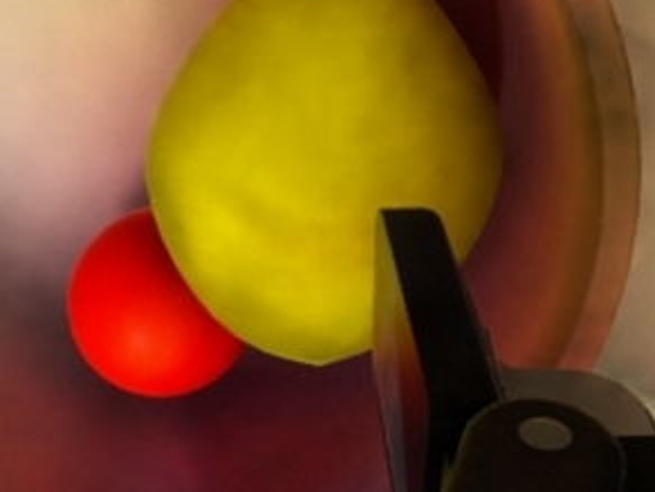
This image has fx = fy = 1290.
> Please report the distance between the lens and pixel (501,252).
174 mm
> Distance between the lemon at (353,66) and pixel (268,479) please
66 mm
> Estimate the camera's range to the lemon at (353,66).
147 mm
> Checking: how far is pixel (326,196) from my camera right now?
149 mm
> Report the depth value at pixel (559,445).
96 mm
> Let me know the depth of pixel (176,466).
189 mm
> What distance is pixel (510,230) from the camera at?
173 mm
